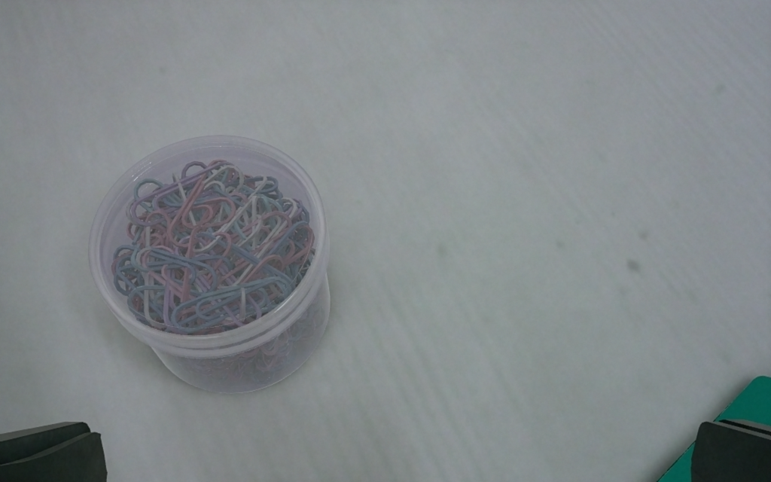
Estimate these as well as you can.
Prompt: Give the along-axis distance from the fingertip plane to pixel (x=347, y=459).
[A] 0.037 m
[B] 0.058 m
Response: [B] 0.058 m

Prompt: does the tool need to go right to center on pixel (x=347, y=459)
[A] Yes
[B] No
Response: [B] No

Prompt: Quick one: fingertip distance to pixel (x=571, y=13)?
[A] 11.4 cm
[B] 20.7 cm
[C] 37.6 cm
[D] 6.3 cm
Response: [B] 20.7 cm

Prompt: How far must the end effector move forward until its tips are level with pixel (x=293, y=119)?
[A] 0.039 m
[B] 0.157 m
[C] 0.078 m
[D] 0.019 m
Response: [B] 0.157 m

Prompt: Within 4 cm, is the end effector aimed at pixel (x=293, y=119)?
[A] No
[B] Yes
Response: [A] No

